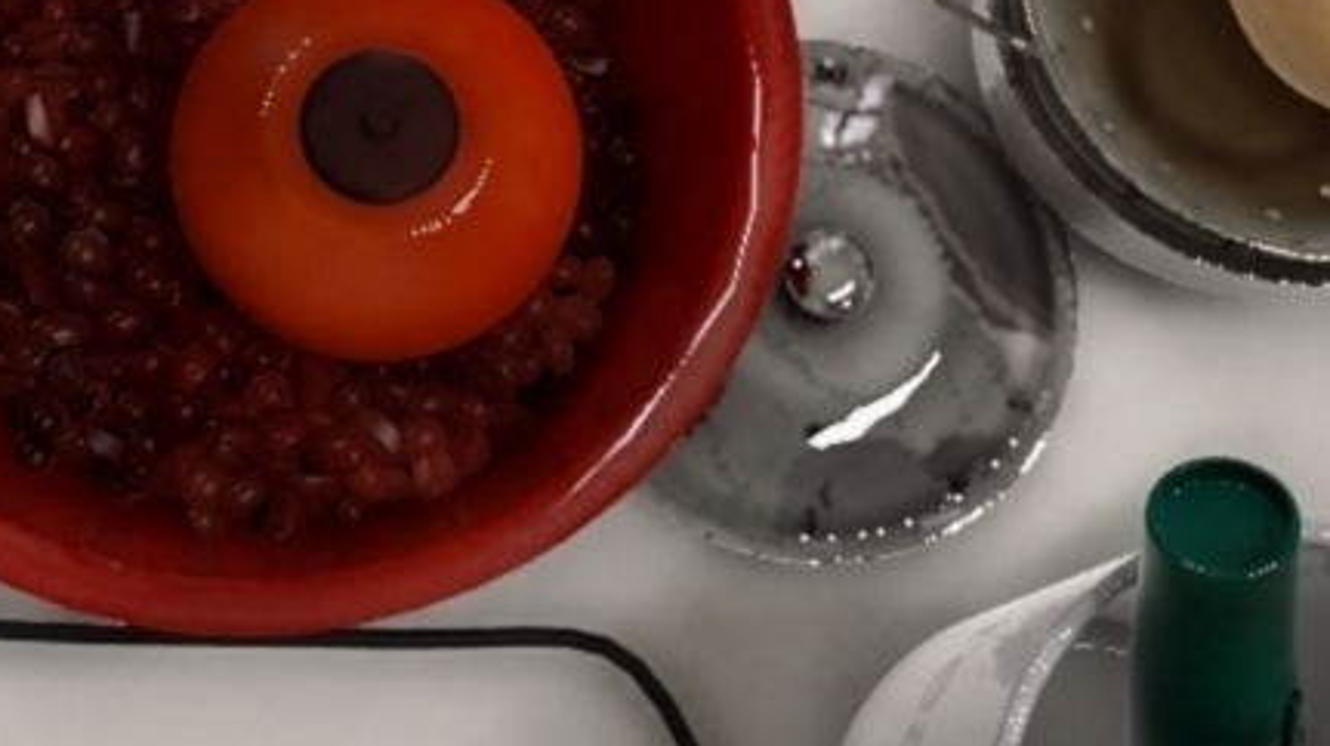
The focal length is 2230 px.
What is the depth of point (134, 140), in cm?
35.4
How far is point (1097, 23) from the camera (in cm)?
39.7
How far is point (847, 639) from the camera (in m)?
0.373
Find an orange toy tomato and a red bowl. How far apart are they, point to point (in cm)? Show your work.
Orange toy tomato: at (402, 146), depth ≈ 32.6 cm
Red bowl: at (714, 53), depth ≈ 35.1 cm
Gap in the image plane ≈ 5.0 cm
Depth gap = 35.1 - 32.6 = 2.5 cm
Straight-line distance = sqrt(gap in the image plane^2 + depth gap^2) = sqrt(5.0^2 + 2.5^2) = 5.6 cm
